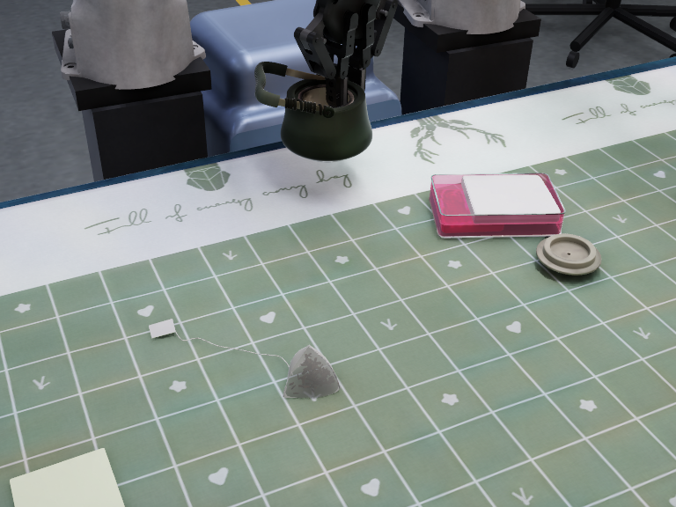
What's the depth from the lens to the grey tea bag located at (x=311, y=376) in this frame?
67.0 centimetres

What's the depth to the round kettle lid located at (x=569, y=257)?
81.3 centimetres

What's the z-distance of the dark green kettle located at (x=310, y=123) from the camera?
85.2 centimetres

